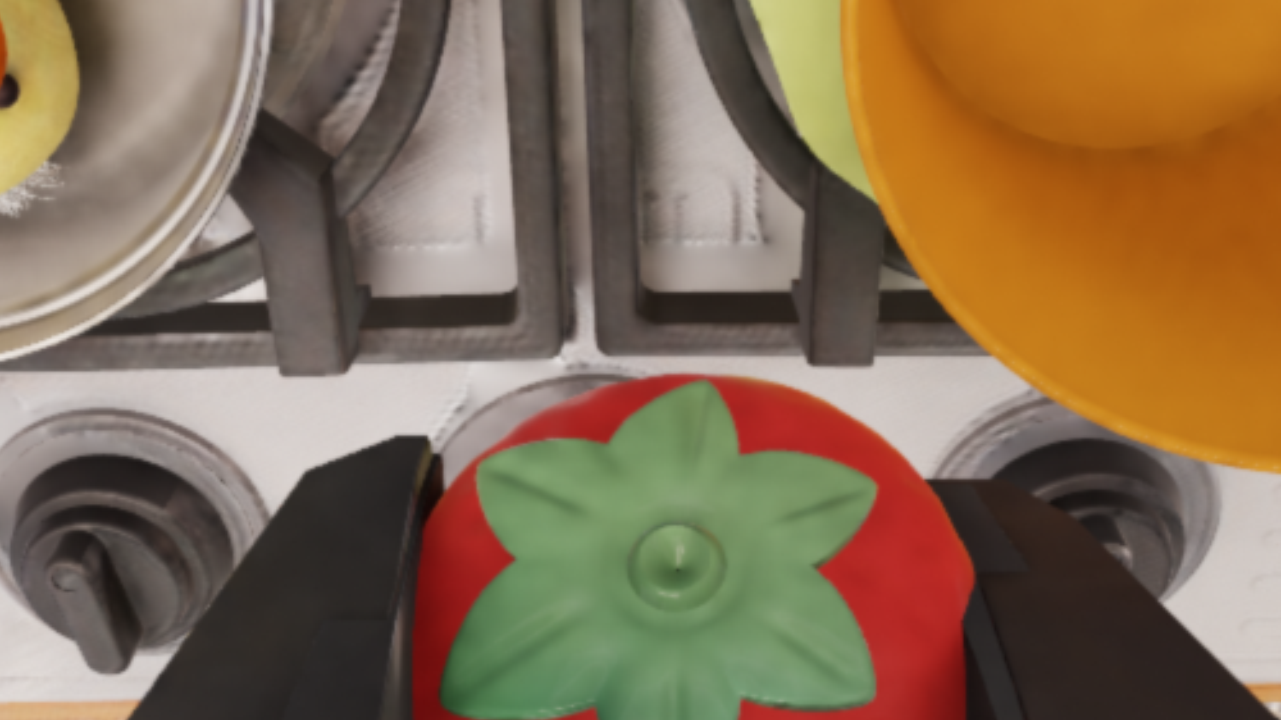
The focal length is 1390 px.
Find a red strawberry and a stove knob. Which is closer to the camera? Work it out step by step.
Red strawberry: at (775, 698), depth ~ 8.1 cm
Stove knob: at (134, 559), depth ~ 21.9 cm
Compare the depths: 8.1 < 21.9
Closer to the camera: red strawberry
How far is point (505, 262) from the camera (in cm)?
21.0
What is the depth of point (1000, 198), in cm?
15.3
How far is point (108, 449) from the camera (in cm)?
22.4
